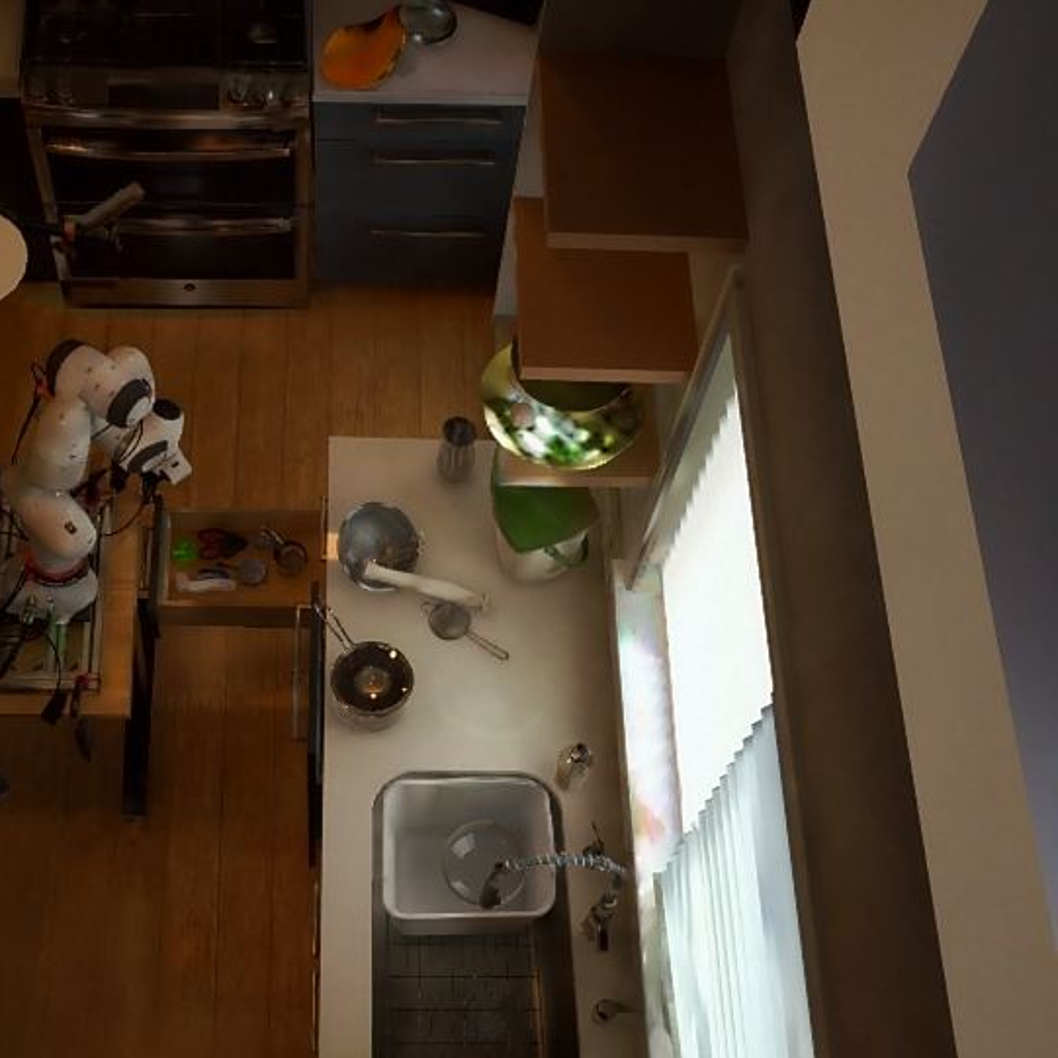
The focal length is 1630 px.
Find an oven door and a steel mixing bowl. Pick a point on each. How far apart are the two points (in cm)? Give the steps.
Oven door: pixel (241, 263), depth ≈ 480.6 cm
Steel mixing bowl: pixel (366, 521), depth ≈ 362.2 cm
Difference across the image ≈ 93.2 cm
Depth difference = 480.6 - 362.2 = 118.4 cm
Total distance = sqrt(difference across the image^2 + depth difference^2) = sqrt(93.2^2 + 118.4^2) = 150.7 cm
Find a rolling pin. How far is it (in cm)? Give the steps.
Location: (442, 587)
Edges: (364, 568), (492, 604)
Apparent size = sqrt((492 - 364)^2 + (604 - 568)^2) = 133 px
Physical size ≈ 29.3 cm
Distance from the camera = focal length * physical size / apparent size = 1630 * 29.3 / 133 = 359.1 cm
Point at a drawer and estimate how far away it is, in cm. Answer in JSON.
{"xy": [378, 182], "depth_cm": 462.8}
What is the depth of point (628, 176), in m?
2.587
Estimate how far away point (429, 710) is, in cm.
348.9
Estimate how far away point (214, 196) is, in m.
4.548
